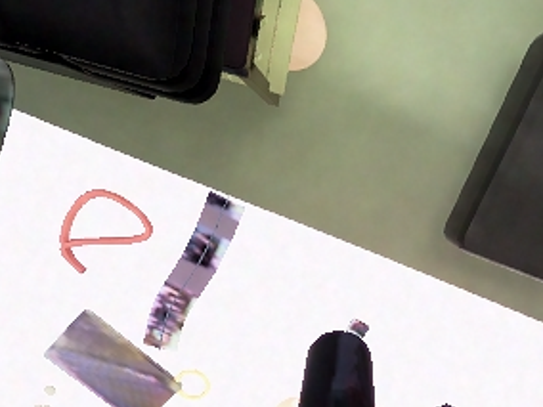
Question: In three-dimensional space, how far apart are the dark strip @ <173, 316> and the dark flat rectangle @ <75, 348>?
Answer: 121 mm

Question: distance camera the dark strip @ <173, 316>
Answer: 386 mm

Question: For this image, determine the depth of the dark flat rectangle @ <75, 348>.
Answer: 409 mm

